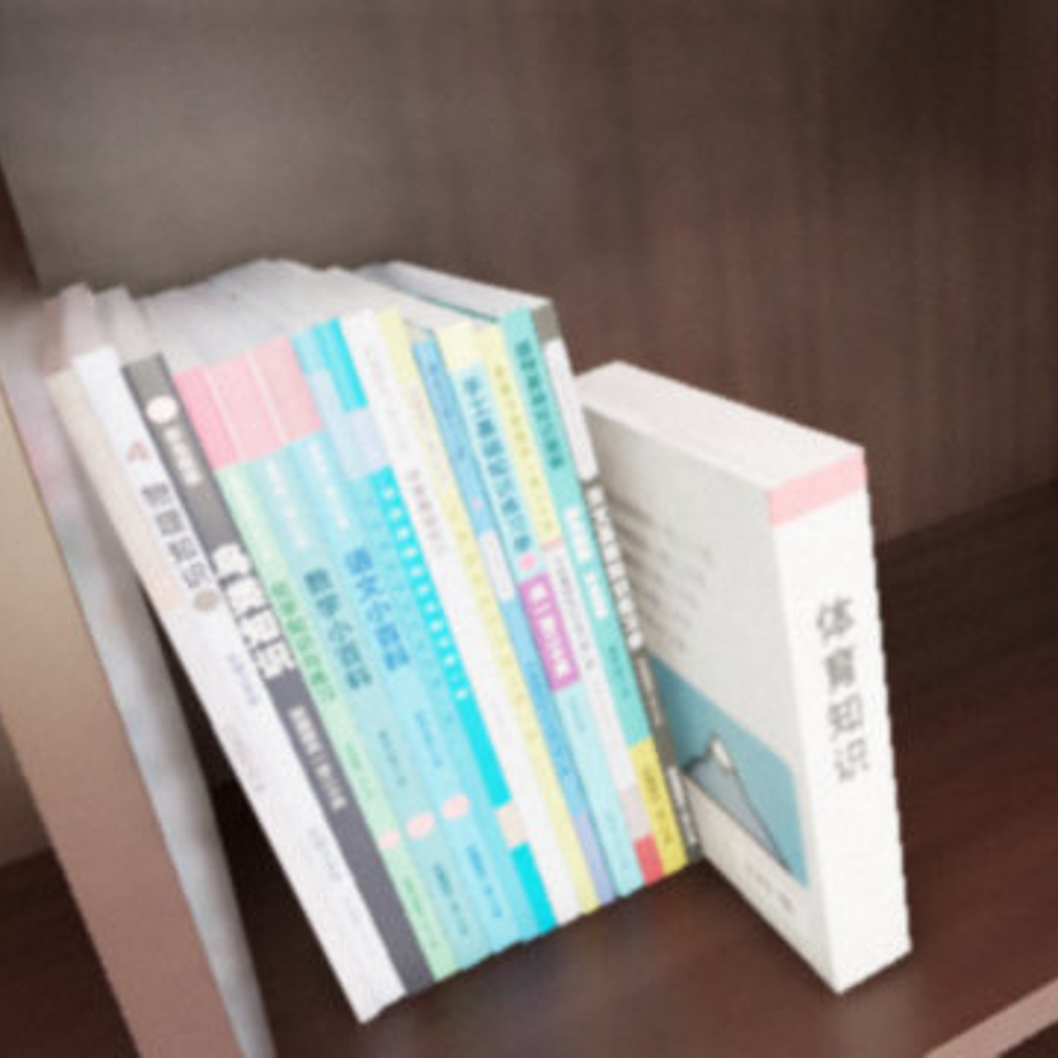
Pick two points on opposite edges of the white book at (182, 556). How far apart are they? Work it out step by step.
Actual size ≈ 27.0 cm
Edges: (62, 288), (384, 1004)
Apparent size = √((384 − 62)² + (1004 − 288)²) = 785 px
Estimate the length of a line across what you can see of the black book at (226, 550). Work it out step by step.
Actual size ≈ 26.7 cm
Edges: (108, 291), (425, 987)
Apparent size = √((425 − 108)² + (987 − 291)²) = 765 px
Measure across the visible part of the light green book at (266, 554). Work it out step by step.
Actual size ≈ 25.7 cm
Edges: (155, 305), (453, 972)
Apparent size = √((453 − 155)² + (972 − 305)²) = 731 px
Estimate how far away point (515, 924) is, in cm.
38.0
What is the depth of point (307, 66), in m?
0.425
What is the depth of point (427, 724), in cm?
33.9
